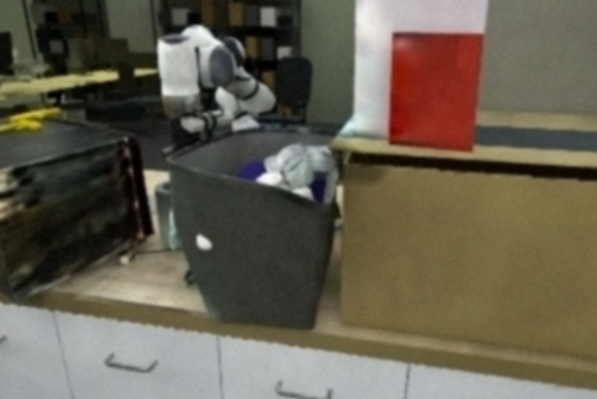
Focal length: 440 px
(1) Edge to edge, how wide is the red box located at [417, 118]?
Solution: Around 12.7 cm
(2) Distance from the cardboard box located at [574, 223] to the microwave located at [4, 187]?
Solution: Around 96.4 cm
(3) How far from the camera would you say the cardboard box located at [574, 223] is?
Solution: Around 66.3 cm
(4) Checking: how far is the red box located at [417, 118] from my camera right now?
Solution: Around 68.1 cm
